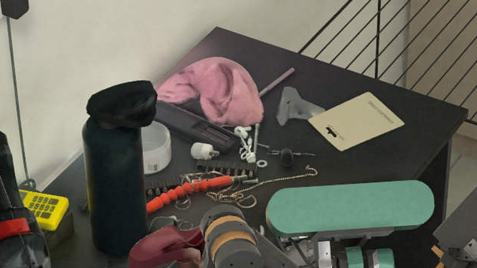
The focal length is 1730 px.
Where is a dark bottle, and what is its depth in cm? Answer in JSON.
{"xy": [109, 229], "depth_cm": 244.5}
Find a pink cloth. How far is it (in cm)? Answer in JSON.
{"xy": [216, 94], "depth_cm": 271.9}
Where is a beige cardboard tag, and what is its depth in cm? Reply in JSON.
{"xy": [348, 117], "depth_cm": 271.5}
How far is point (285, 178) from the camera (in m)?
2.606
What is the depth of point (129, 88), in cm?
235.6
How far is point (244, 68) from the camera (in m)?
2.783
